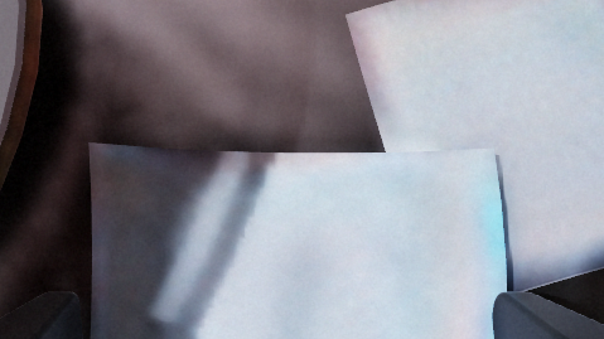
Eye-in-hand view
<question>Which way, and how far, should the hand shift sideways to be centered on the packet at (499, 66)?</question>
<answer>3.6 cm right</answer>
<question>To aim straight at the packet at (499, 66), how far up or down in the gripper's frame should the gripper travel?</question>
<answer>3.3 cm up</answer>
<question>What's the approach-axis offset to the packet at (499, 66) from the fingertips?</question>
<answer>2.2 cm</answer>
